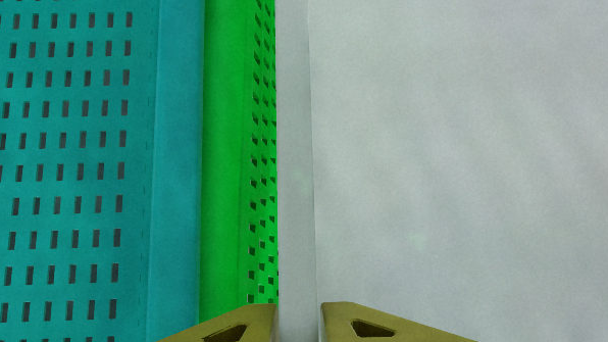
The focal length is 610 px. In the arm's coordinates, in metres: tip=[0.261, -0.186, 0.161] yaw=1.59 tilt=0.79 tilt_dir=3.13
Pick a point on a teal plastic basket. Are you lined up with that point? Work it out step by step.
Teal plastic basket: pixel (158, 134)
Spot straight below the gripper: (294, 329)
Gap right in the picture: about -0.038 m
Gap up in the picture: about 0.054 m
Picture right, in the arm's axes = (cos(yaw), sin(yaw)) = (cos(1.59), sin(1.59)) = (-0.019, 1.000)
Picture up, in the arm's axes = (-sin(yaw), cos(yaw)) = (-1.000, -0.019)
Move = gap right * picture right + gap up * picture up = -0.038 * (-0.019, 1.000) + 0.054 * (-1.000, -0.019) = (-0.053, -0.039) m
Target = tip + move = (0.261, -0.186) + (-0.053, -0.039) = (0.208, -0.225) m
Distance to move = sqrt((-0.053)^2 + (-0.039)^2) = 0.066 m
Lined up (within 0.02 m)? 0.066 >= 0.02, so no
